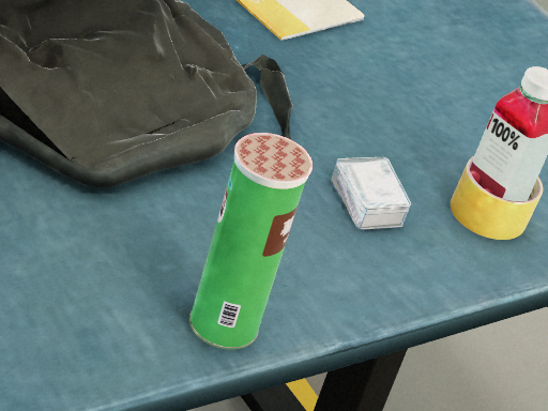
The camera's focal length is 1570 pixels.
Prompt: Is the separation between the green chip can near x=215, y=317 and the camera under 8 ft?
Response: Yes

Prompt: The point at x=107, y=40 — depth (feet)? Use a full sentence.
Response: The estimated depth of the point at x=107, y=40 from the camera is 5.6 ft.

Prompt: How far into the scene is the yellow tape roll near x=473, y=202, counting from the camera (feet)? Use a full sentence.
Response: The distance between the lens and the yellow tape roll near x=473, y=202 is 5.6 ft.

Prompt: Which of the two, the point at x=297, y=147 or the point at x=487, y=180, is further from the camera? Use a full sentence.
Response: In terms of distance to the camera, between the point at x=297, y=147 and the point at x=487, y=180 the larger belongs to the point at x=487, y=180.

